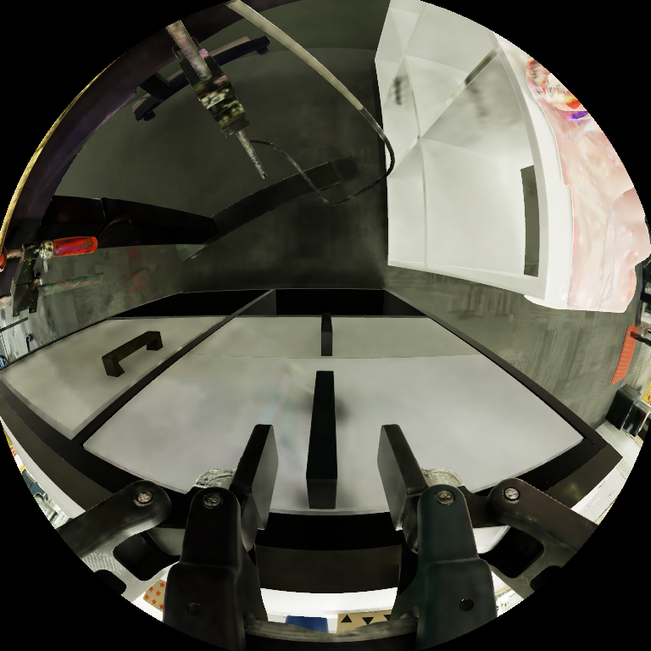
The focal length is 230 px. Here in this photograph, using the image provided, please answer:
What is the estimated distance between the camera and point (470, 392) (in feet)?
0.525

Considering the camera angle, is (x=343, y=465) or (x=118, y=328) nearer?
(x=343, y=465)

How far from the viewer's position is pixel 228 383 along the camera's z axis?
0.587ft

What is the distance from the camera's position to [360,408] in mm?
151

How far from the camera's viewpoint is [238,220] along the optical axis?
62.8cm

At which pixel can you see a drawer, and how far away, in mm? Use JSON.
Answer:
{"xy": [409, 343], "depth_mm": 268}

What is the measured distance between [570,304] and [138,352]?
0.492 meters

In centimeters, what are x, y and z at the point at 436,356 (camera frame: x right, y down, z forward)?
(12.0, 3.3, 23.2)

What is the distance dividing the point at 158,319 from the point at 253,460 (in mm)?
451

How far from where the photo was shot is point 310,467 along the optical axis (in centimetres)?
7.5

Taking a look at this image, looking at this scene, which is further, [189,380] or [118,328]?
[118,328]

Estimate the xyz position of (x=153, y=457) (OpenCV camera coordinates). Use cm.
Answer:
(-9.7, 7.4, 9.2)

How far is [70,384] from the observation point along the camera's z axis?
129 mm

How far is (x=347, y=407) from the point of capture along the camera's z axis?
6.04 inches

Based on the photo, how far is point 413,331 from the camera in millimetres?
312

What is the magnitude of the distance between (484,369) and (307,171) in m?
0.677

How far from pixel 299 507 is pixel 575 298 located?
0.301m

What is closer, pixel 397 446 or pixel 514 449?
pixel 397 446
